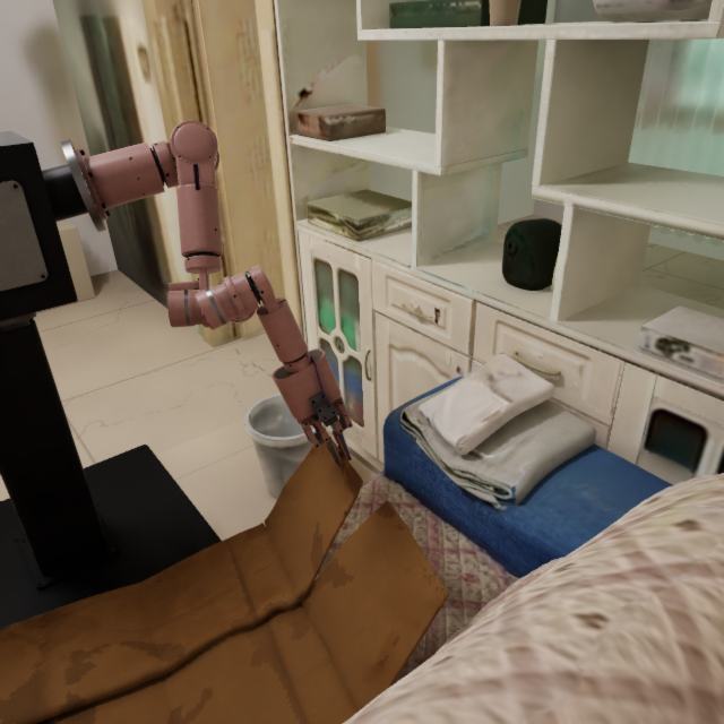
Question: Please compare the point at x=394, y=369 and the point at x=604, y=468 and say which is nearer to the camera. Tell me briefly.
Answer: The point at x=604, y=468, I think.

Question: Please compare the cabinet drawer at x=602, y=373 and the point at x=363, y=268 and say which is nearer to the camera. Tell me briefly.
Answer: The cabinet drawer at x=602, y=373, I think.

Question: Please compare the brown case at x=320, y=127 and the point at x=497, y=699 and say which is nearer to the camera. Tell me briefly.
Answer: The point at x=497, y=699, I think.

Question: Please compare the point at x=134, y=466 and the point at x=442, y=557 and say which is nearer to the camera. Tell me briefly.
Answer: The point at x=442, y=557, I think.

Question: Please compare the point at x=488, y=641 and the white carton at x=688, y=345 and say which is nearer to the camera. Tell me briefly.
Answer: The point at x=488, y=641, I think.

Question: Is the white folded cloth at x=482, y=413 less than 3 metres out from the lens? Return a boolean.
Answer: true

